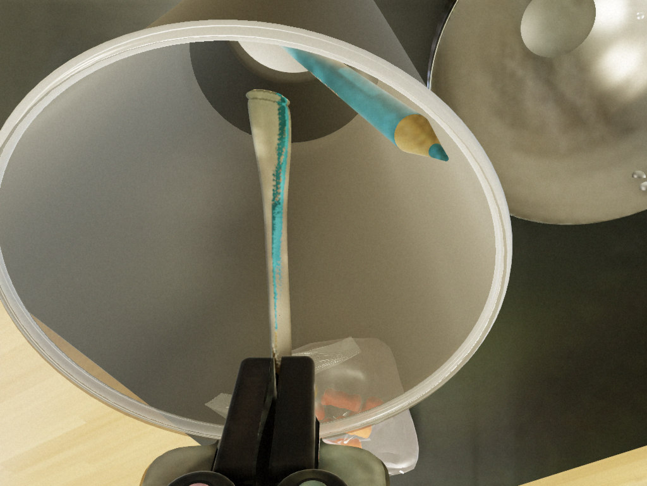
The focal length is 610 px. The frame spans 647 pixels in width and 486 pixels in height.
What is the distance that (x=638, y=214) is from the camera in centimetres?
31.5

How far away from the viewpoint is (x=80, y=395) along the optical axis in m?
1.504

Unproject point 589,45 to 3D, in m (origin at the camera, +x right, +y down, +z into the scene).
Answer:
(0.112, -0.083, 0.260)

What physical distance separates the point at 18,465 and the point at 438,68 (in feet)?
6.010

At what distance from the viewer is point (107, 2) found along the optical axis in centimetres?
25.3

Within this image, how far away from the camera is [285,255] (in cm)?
15.2

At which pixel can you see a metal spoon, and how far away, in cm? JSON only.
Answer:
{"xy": [273, 155], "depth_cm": 16.7}

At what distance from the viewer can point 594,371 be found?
1.274ft

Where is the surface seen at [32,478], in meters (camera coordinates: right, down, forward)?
(-0.819, 0.662, 1.729)

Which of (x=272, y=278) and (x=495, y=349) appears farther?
(x=495, y=349)

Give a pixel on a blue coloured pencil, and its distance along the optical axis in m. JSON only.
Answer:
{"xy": [407, 132], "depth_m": 0.109}

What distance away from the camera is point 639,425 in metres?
0.421

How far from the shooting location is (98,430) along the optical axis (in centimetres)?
159.0

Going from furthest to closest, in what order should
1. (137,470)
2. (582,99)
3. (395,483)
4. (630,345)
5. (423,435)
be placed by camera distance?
(137,470) → (395,483) → (423,435) → (630,345) → (582,99)

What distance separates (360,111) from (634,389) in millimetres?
352

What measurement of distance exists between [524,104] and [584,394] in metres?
0.224

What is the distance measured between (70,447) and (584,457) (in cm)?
152.0

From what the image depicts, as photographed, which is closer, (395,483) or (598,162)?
(598,162)

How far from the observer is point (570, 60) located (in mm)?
263
